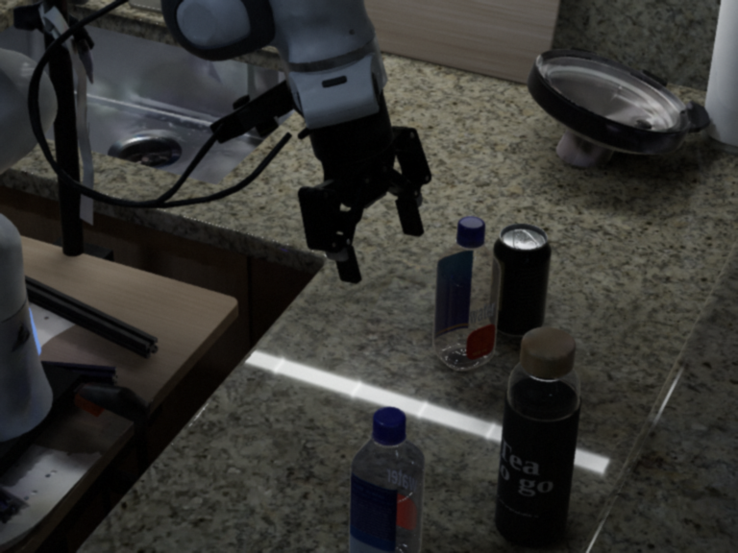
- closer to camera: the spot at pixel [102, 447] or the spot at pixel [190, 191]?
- The spot at pixel [102, 447].
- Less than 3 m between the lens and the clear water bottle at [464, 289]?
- Yes.
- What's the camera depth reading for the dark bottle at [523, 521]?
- 1.56 m.
